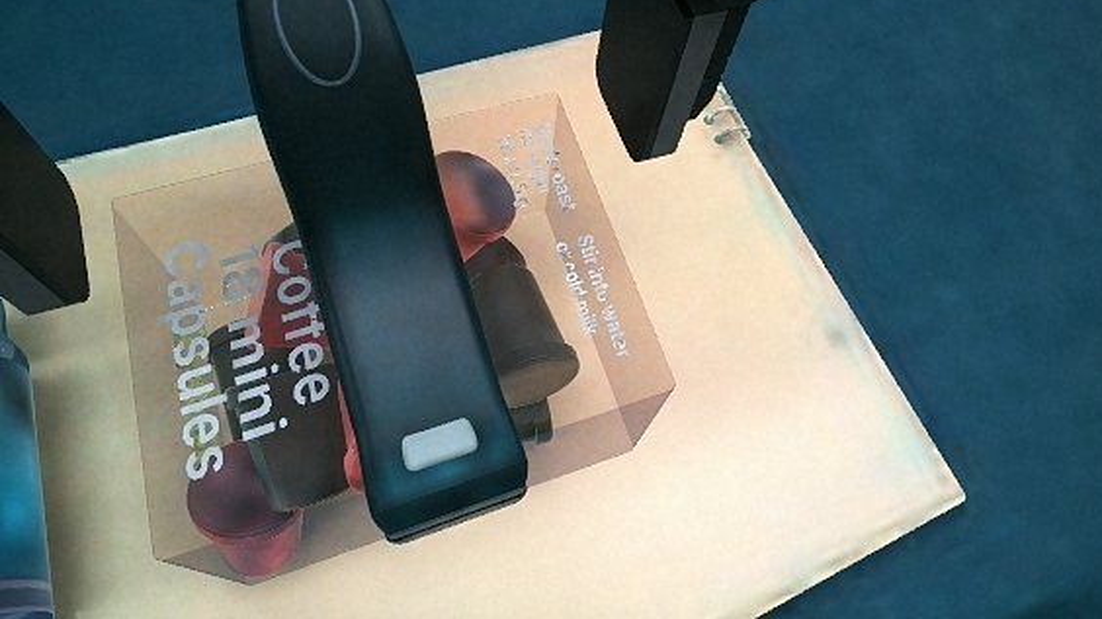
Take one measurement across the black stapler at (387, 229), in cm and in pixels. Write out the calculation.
Physical span ≈ 2.5 cm
Opposite edges: (305, 254), (448, 212)
Apparent span = √((448 − 305)² + (254 − 212)²) = 149 px
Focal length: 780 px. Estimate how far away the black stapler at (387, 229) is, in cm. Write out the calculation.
Distance from the camera = focal length × physical span ÷ apparent span = 780 × 2.5 ÷ 149 = 13.1 cm
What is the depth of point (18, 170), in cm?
10.1
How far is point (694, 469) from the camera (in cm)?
24.4
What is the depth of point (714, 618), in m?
0.226
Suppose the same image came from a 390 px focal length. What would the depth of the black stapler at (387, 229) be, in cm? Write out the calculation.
Distance from the camera = focal length × physical span ÷ apparent span = 390 × 2.5 ÷ 149 = 6.5 cm
